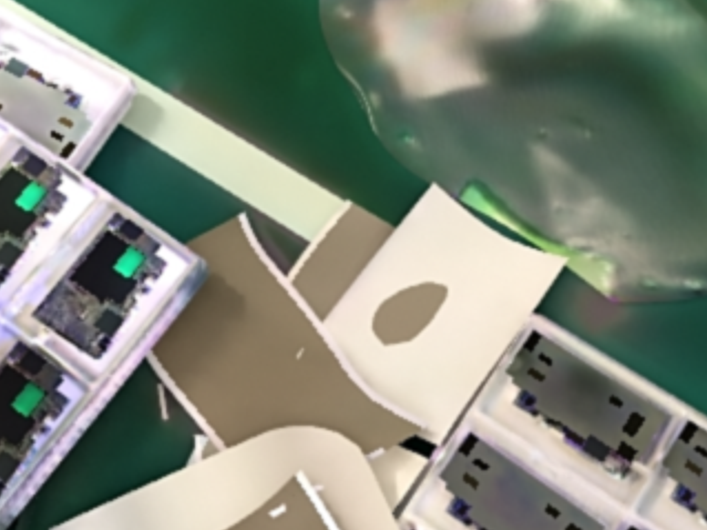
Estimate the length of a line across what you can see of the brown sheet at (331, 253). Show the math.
Real span ~ 4.1 cm
Edges: (313, 239), (358, 275)
Span in pixels = sqrt((358 - 313)**2 + (275 - 239)**2) = 58 px
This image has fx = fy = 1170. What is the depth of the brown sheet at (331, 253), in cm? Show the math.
Distance from the camera = focal length * real span / span in pixels = 1170 * 4.1 / 58 = 82.7 cm
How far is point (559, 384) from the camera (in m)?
0.743
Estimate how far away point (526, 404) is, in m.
0.738
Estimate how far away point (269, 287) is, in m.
0.797
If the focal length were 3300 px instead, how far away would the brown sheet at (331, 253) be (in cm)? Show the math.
Distance from the camera = focal length * real span / span in pixels = 3300 * 4.1 / 58 = 233.3 cm
